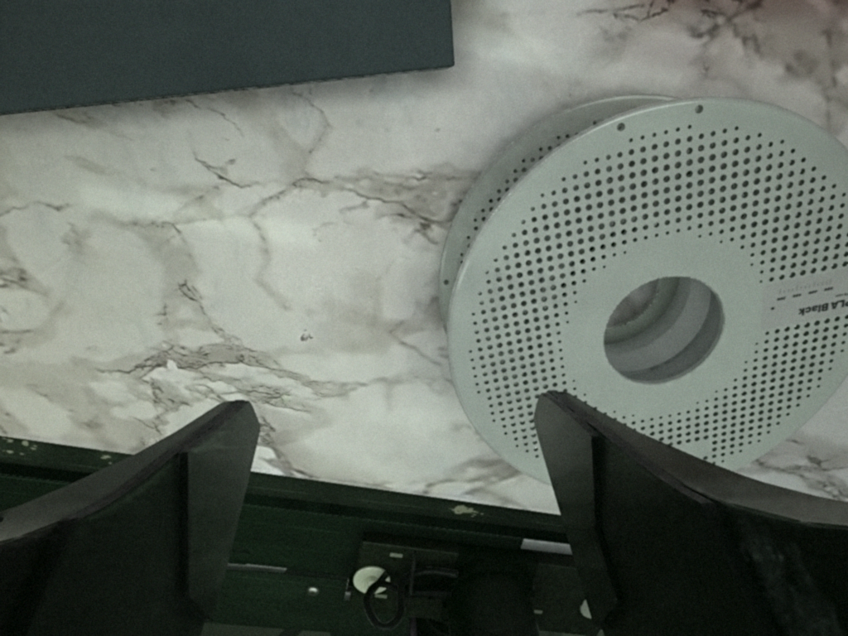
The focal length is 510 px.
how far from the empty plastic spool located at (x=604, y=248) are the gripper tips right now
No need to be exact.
Roughly 0.12 meters
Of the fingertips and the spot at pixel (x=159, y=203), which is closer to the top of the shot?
The spot at pixel (x=159, y=203)
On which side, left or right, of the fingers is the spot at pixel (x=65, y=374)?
Left
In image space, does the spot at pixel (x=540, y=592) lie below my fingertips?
Yes
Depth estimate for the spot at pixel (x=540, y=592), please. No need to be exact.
Roughly 0.39 meters
